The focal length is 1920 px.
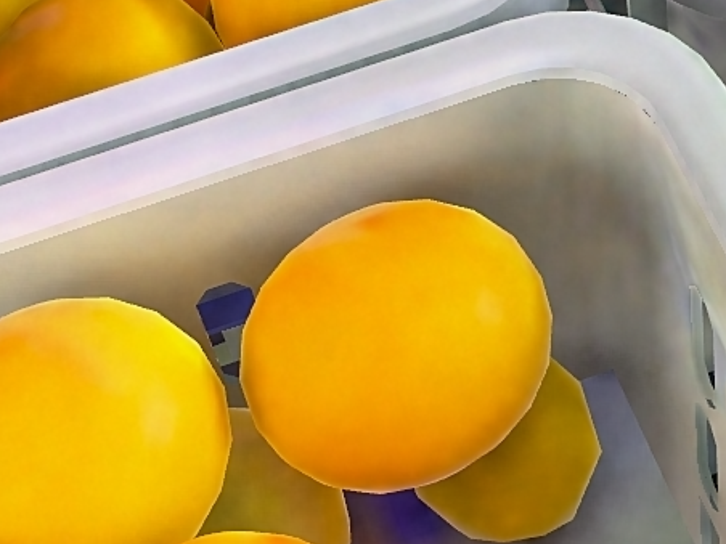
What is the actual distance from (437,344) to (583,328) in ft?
0.341

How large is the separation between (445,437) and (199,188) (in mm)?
68

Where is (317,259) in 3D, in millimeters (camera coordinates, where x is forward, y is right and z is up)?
(357, -8, 2)

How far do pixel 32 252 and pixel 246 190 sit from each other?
4.2 centimetres

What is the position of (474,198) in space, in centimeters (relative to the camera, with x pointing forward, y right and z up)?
(39.6, 2.3, 1.5)

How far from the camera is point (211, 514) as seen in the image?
38.4 cm

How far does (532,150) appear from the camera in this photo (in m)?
0.388

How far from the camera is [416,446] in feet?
1.150

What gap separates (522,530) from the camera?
0.401 m

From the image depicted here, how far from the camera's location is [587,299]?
43.2 centimetres

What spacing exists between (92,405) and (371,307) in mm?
52

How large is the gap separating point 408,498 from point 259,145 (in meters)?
0.104

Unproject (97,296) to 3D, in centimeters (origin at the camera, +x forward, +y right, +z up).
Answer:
(38.5, -5.3, -0.5)

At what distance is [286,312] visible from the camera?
35.4 centimetres

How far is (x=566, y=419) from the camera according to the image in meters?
0.396

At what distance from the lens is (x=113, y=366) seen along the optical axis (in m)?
0.344

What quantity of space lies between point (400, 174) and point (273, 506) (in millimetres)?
71

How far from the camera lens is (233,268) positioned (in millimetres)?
391
